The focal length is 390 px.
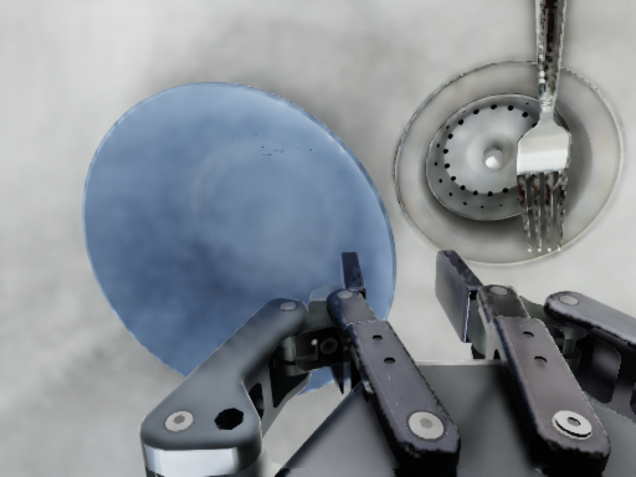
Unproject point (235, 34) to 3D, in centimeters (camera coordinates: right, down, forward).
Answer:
(-4.8, -11.8, 22.8)

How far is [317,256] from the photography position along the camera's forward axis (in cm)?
25.3

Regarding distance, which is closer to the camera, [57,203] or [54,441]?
[54,441]

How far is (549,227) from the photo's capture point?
22.3 centimetres

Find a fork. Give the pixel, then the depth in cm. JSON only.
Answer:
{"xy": [538, 152], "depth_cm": 21.8}

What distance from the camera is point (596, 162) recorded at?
20.8 centimetres

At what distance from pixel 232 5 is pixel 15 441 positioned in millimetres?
266

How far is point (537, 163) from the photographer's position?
221mm

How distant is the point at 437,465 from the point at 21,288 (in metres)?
0.27

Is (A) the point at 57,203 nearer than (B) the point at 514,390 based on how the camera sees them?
No

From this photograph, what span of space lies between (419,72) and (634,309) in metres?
0.18

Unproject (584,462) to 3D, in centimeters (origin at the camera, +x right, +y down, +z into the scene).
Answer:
(4.4, 3.7, 6.4)

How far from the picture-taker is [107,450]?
0.21 m

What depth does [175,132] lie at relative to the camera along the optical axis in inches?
8.57

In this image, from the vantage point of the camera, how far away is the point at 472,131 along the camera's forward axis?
240 millimetres

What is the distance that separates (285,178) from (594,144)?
0.17 meters

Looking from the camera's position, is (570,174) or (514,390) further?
(570,174)

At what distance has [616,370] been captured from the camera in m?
0.11
